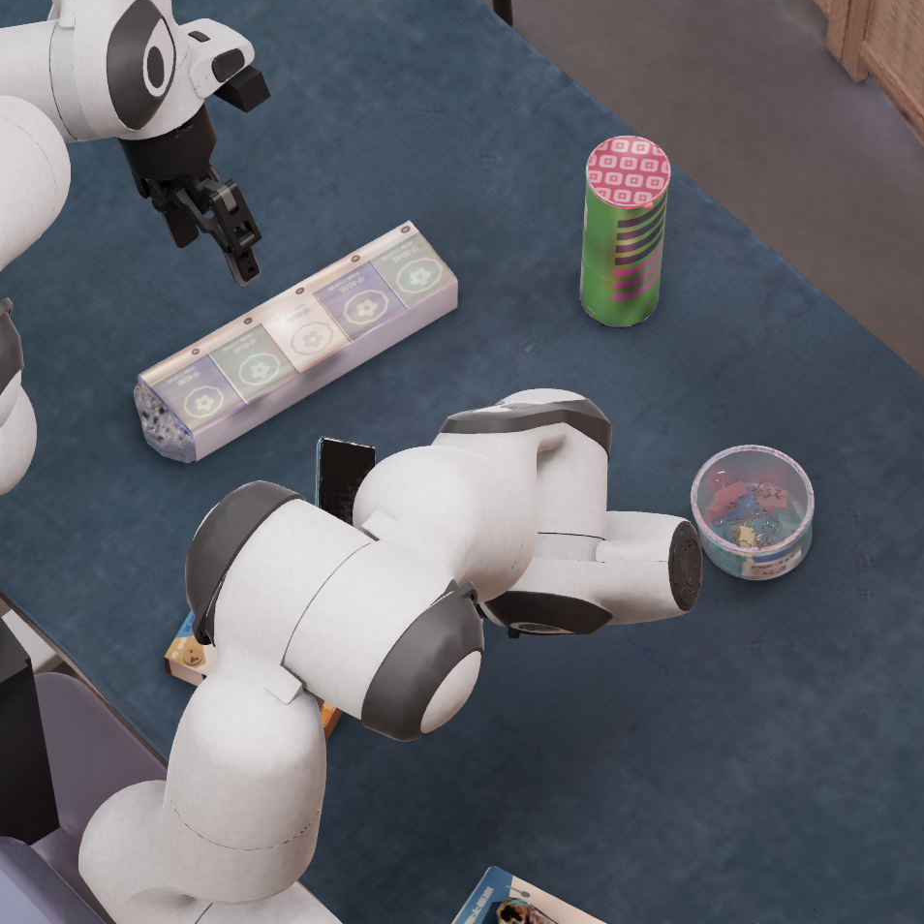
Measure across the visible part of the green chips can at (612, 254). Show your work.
Actual size ~ 6.7 cm
Edge pixels: (582, 253), (661, 258)
Size in the image = sqrt((661 - 582)**2 + (258 - 253)**2) = 79 px
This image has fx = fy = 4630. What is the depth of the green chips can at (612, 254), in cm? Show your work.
Depth = focal length * actual size / size in the image = 4630 * 6.7 / 79 = 392.7 cm
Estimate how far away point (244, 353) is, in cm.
395.2
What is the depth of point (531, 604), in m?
3.47
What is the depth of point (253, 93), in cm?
368.8
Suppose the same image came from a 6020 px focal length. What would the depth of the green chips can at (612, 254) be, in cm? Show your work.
Depth = focal length * actual size / size in the image = 6020 * 6.7 / 79 = 510.6 cm
